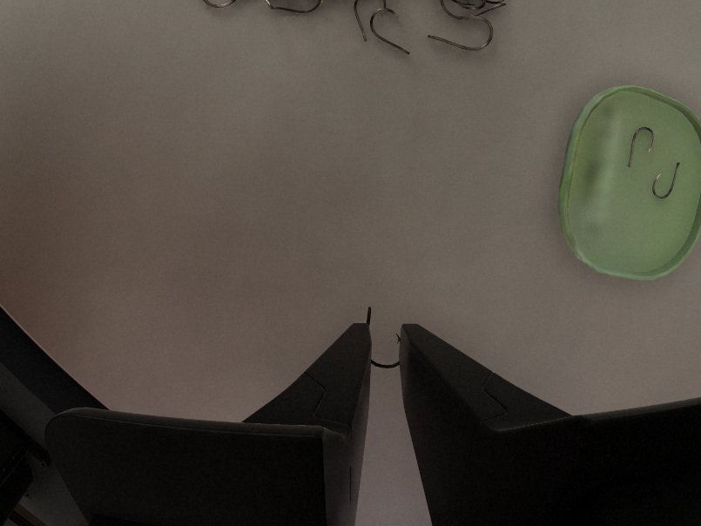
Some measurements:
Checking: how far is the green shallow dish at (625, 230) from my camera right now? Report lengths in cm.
12.3 centimeters
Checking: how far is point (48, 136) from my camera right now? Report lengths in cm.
11.9 centimeters
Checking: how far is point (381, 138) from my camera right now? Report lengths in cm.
12.0 centimeters
